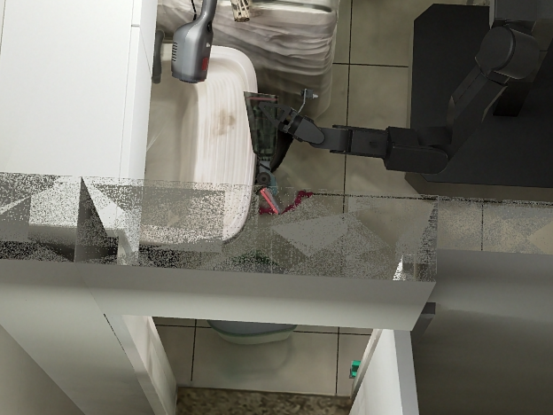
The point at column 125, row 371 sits 4.1 metres from the camera.
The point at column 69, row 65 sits 3.4 metres from the camera.
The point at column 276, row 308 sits 3.2 metres from the camera.
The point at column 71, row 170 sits 3.3 metres from the camera.
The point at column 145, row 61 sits 3.6 metres from the camera.
